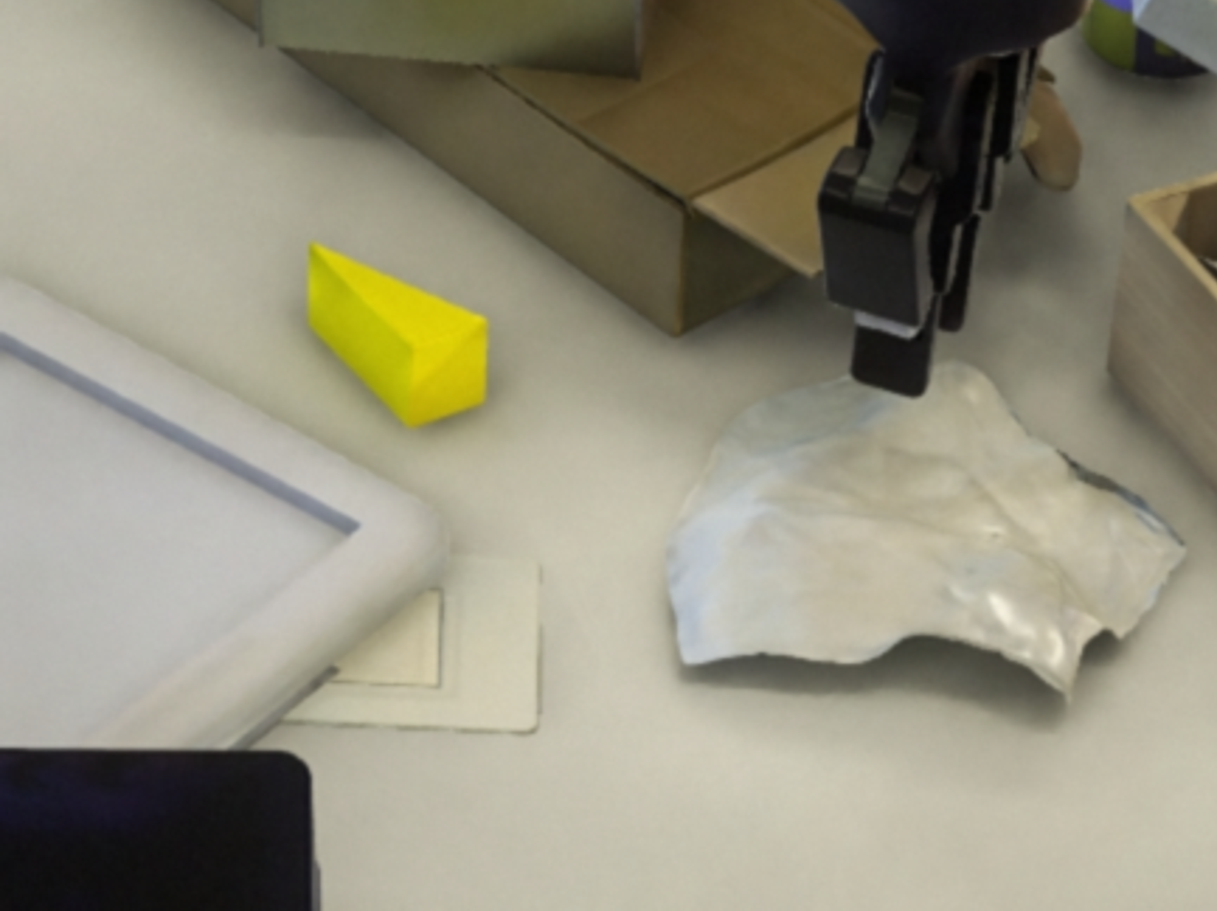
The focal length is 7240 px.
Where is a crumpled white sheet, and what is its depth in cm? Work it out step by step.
Location: (982, 535)
Opposite edges: (688, 497), (1185, 548)
Apparent span = √((1185 - 688)² + (548 - 497)²) = 500 px
Real span ≈ 14.0 cm
Depth = focal length · real span / apparent span = 7240 · 14.0 / 500 = 202.7 cm
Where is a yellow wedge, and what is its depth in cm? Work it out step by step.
Location: (420, 361)
Opposite edges: (368, 386), (412, 286)
Apparent span = √((412 - 368)² + (386 - 286)²) = 109 px
Real span ≈ 3.3 cm
Depth = focal length · real span / apparent span = 7240 · 3.3 / 109 = 219.2 cm
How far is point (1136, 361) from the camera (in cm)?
206.9
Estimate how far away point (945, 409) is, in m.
2.061
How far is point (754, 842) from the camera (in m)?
1.916
